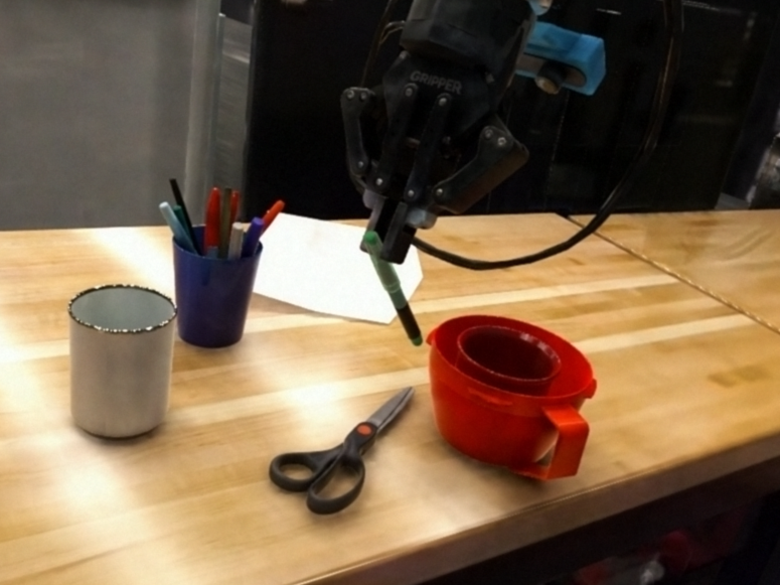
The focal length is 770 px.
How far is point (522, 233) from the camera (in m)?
1.204
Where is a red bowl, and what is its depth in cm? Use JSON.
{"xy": [506, 425], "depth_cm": 59.4}
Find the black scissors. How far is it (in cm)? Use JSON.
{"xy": [332, 461], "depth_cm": 58.3}
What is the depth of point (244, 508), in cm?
53.3
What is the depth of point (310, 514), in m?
0.541
